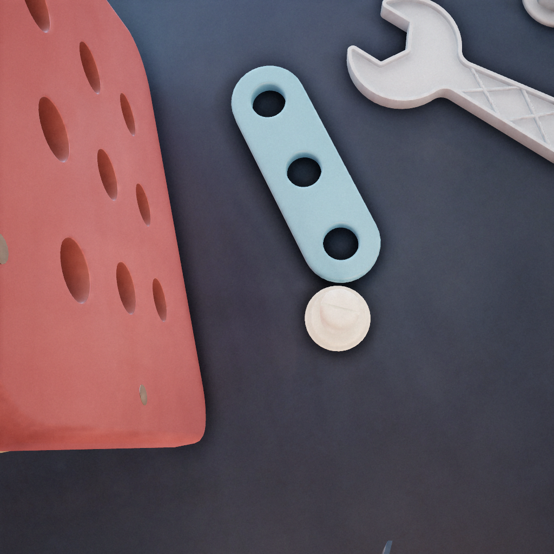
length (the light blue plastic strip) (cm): 10
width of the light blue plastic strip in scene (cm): 3
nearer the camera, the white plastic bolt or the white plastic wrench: white plastic bolt
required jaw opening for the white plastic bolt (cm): 3
